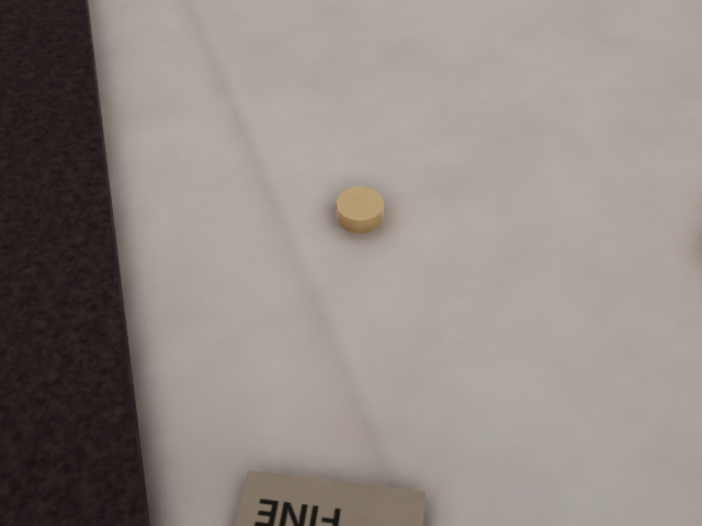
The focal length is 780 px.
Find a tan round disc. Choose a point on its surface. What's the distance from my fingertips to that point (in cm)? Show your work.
Where the fingertips would meet: at (343, 479), depth ≈ 11.5 cm
Tan round disc: at (364, 212), depth ≈ 32.2 cm
Ahead = object depth - fingertip depth = 32.2 - 11.5 = 20.7 cm
Right of the fingertips ≈ 0.3 cm
Down from the fingertips ≈ -5.1 cm
Straight-line distance = √(ahead² + right² + down²) = √(20.7² + 0.3² + (-5.1)²) = 21.3 cm
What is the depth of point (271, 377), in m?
0.28
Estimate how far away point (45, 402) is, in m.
0.26
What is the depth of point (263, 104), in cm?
38.0
